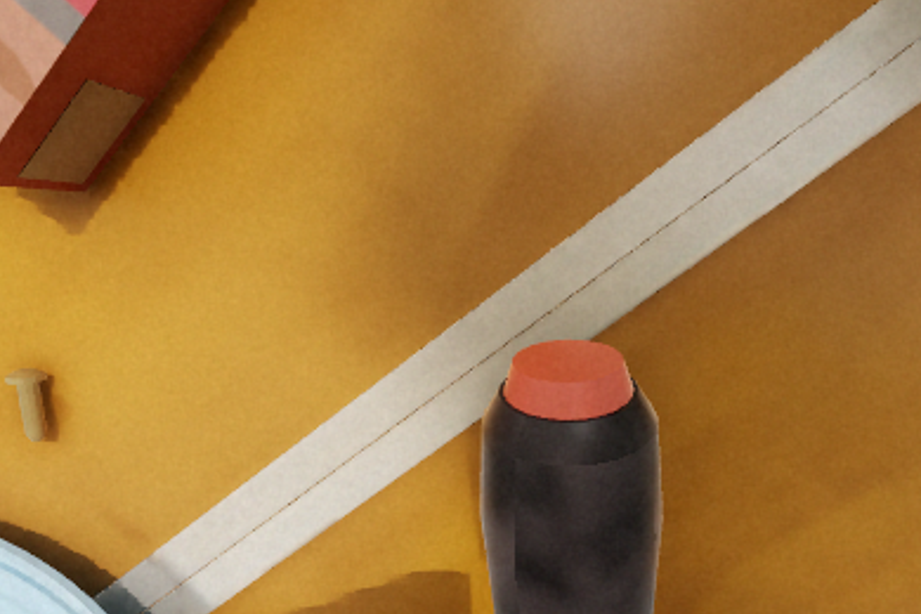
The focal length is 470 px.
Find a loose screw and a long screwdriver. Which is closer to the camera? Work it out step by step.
Loose screw: at (20, 379), depth ~ 10.5 cm
Long screwdriver: at (579, 527), depth ~ 5.3 cm
Depths: 5.3 < 10.5
Answer: long screwdriver
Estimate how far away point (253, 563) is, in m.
0.124
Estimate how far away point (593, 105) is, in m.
0.099
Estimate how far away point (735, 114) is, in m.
0.099
